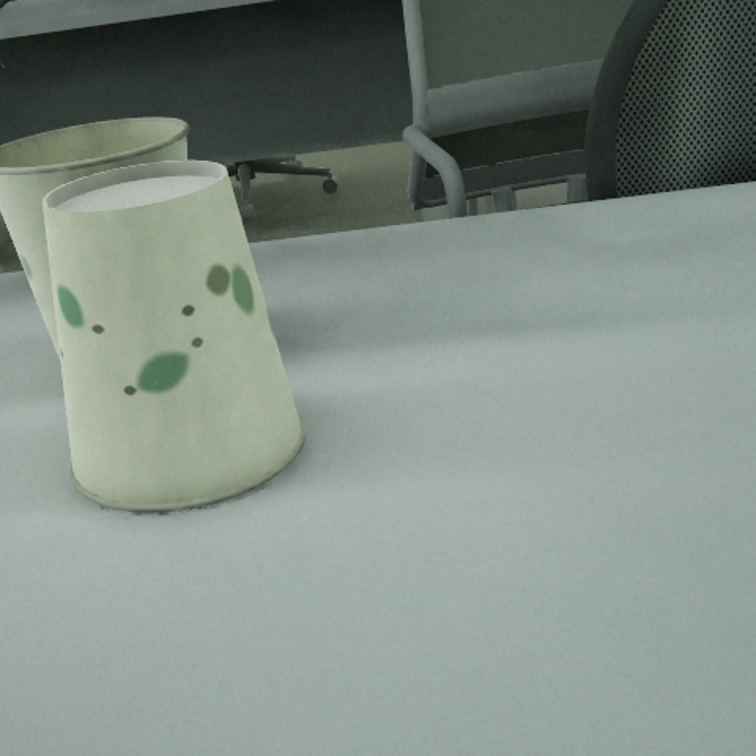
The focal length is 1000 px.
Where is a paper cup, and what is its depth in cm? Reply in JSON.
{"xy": [155, 279], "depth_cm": 25.8}
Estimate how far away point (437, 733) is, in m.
0.19
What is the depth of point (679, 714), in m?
0.19
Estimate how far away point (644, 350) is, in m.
0.33
